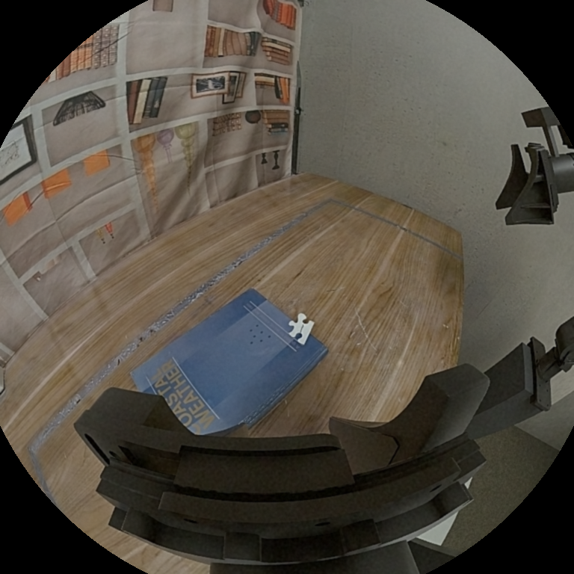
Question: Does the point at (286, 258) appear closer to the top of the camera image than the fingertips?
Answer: yes

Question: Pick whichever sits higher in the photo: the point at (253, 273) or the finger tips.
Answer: the point at (253, 273)

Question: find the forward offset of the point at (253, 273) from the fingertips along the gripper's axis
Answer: 32.1 cm

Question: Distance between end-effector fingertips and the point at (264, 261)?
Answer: 35.7 cm

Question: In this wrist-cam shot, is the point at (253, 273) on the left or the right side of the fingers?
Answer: left

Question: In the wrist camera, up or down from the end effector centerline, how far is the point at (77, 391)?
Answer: down by 9.7 cm

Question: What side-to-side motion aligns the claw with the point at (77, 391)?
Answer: left by 35.1 cm

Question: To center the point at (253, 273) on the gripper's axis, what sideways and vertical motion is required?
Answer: left by 4.6 cm / up by 4.6 cm

